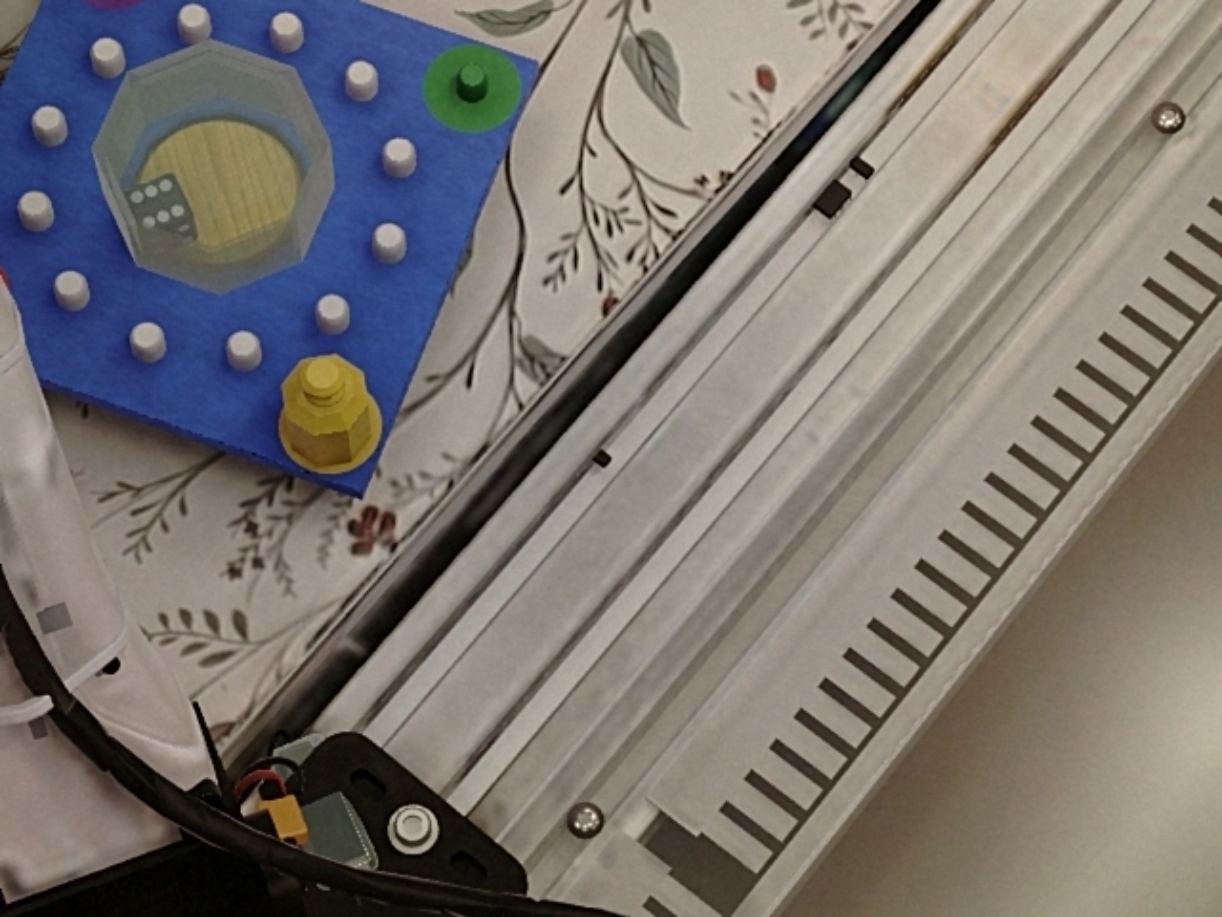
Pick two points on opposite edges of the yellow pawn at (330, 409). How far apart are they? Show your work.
True size ≈ 2.2 cm
Edges: (286, 417), (368, 404)
Size in the image = sqrt((368 - 286)^2 + (417 - 404)^2) = 83 px
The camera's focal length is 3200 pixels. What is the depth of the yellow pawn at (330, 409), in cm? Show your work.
Depth = focal length * true size / size in the image = 3200 * 2.2 / 83 = 84.8 cm
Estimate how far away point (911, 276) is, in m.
0.938
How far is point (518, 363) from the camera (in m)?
0.914
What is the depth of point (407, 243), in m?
0.893
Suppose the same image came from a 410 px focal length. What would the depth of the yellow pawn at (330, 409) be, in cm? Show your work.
Depth = focal length * true size / size in the image = 410 * 2.2 / 83 = 10.9 cm
